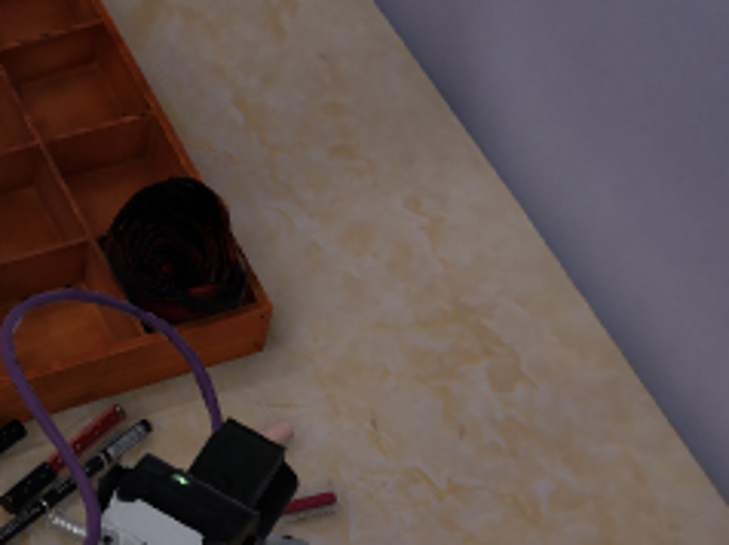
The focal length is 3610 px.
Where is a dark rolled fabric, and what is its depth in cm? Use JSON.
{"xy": [157, 246], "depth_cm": 232.6}
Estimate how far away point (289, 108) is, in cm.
248.9
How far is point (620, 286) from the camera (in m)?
2.35
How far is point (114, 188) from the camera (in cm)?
242.8
